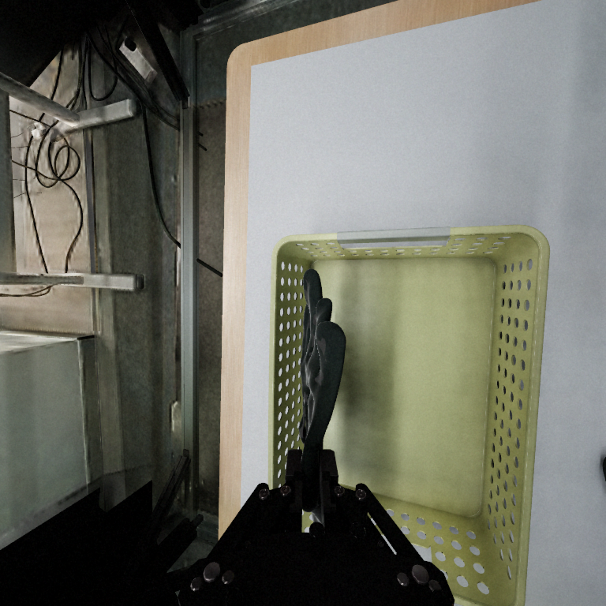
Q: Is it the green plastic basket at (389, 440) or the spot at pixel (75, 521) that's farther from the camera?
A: The spot at pixel (75, 521).
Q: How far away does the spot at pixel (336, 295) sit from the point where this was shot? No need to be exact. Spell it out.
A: Thirty-two centimetres.
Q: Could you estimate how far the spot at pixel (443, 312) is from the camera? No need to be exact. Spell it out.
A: Twenty-eight centimetres.
